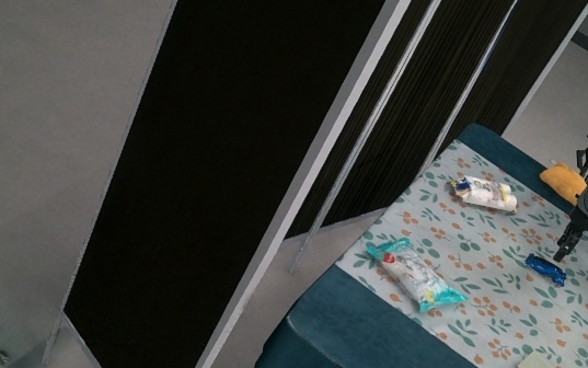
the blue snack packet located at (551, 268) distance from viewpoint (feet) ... 9
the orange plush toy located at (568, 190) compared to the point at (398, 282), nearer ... point at (398, 282)
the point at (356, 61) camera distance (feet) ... 5
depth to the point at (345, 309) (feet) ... 7
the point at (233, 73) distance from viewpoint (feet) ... 6
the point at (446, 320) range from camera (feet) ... 8
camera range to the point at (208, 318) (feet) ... 7
